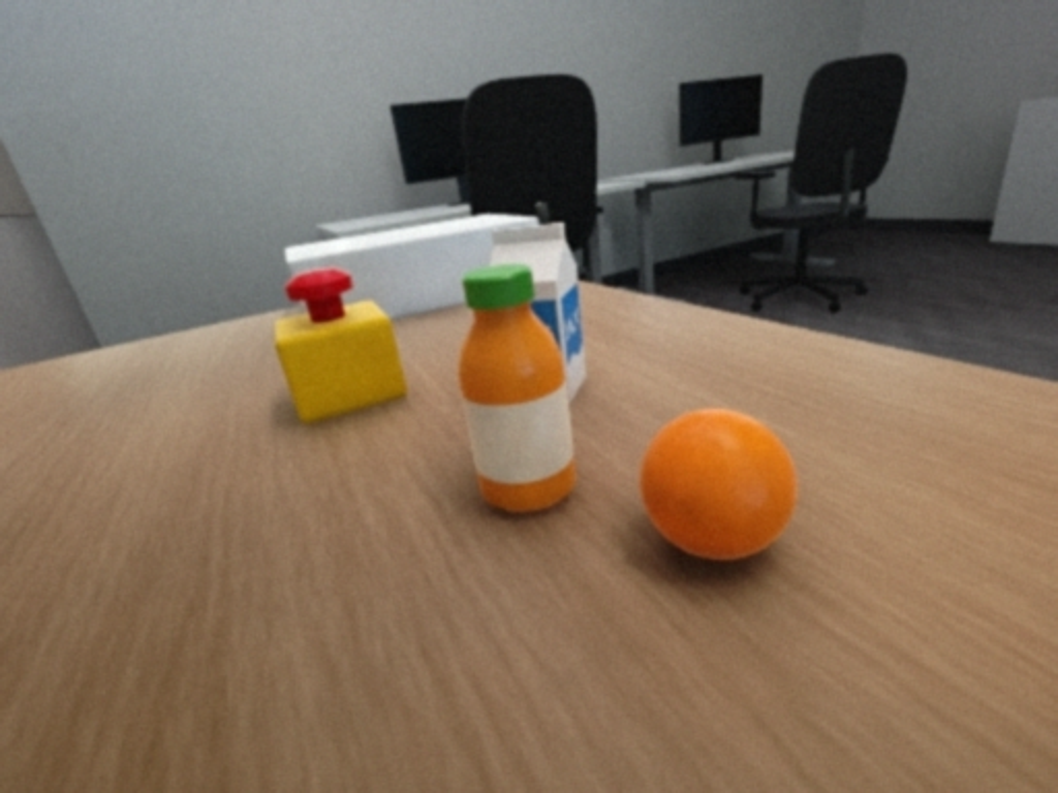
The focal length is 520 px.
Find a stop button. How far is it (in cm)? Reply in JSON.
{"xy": [356, 362], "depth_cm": 32.2}
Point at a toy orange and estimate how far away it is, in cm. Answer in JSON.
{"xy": [718, 496], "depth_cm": 15.3}
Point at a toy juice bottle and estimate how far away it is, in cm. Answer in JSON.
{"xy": [496, 383], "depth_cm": 18.8}
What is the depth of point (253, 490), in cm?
25.9
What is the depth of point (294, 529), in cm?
22.4
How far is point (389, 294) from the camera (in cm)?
53.3
